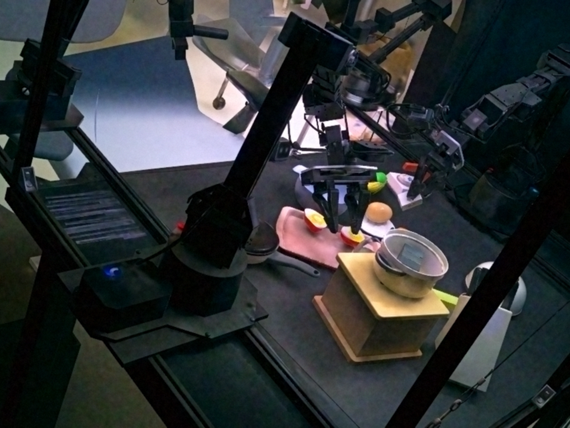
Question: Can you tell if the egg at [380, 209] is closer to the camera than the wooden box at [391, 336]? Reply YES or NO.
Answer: NO

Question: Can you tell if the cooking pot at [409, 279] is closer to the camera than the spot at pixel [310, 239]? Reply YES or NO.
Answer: YES

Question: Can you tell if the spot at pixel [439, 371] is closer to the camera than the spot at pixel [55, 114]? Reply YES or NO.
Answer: YES

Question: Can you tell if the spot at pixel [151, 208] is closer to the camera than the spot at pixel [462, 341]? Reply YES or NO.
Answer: NO

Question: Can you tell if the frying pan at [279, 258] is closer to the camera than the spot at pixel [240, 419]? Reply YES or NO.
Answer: NO

